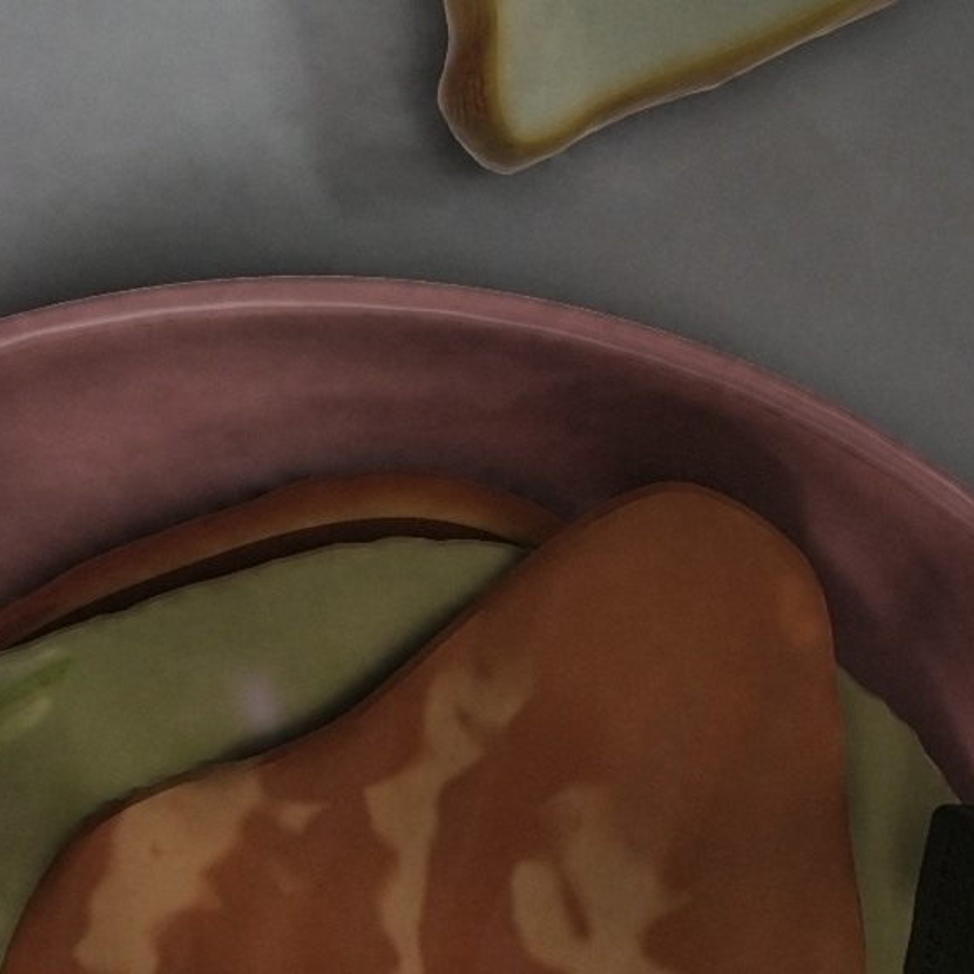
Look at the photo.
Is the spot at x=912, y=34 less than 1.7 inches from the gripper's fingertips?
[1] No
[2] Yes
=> [1] No
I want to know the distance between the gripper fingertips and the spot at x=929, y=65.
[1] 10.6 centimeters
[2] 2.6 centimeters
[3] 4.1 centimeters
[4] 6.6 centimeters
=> [1] 10.6 centimeters
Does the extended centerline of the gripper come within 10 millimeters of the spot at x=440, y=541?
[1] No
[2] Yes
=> [1] No
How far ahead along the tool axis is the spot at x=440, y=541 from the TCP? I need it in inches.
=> 0.4 inches
